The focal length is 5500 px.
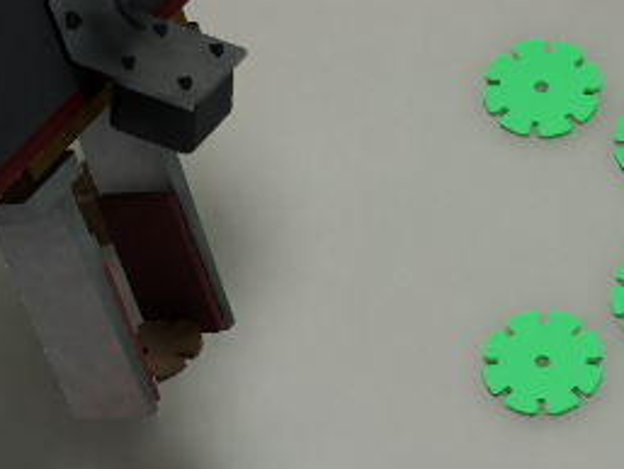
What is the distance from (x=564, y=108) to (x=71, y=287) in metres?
0.210

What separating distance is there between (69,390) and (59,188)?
2.79 inches

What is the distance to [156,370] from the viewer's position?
1.408 meters

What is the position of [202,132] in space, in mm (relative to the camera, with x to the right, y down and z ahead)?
(-27, -25, 1358)

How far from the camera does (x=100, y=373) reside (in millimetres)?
1397

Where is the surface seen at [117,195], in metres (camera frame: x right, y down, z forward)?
(-0.050, -0.010, 1.417)

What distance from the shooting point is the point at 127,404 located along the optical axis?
139.9cm

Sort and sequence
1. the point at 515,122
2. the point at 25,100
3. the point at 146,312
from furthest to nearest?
the point at 515,122 → the point at 146,312 → the point at 25,100

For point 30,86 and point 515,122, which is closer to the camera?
point 30,86

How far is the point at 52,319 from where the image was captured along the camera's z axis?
1394 mm

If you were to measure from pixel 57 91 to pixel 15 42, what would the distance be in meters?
0.020

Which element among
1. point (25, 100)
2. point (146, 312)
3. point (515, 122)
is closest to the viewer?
point (25, 100)

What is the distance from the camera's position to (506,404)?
1.487 m

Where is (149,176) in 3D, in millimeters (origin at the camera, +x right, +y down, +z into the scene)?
(-42, -15, 1410)

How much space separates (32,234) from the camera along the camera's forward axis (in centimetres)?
137.8

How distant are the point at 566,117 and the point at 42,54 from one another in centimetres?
23.5

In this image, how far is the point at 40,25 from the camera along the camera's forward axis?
1349 millimetres

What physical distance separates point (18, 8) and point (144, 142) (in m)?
0.076

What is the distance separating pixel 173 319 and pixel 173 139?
0.087m

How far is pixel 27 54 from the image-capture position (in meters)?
1.344

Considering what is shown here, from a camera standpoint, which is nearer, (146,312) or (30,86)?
(30,86)

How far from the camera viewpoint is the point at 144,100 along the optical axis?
1356 mm

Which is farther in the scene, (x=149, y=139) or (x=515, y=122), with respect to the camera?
(x=515, y=122)
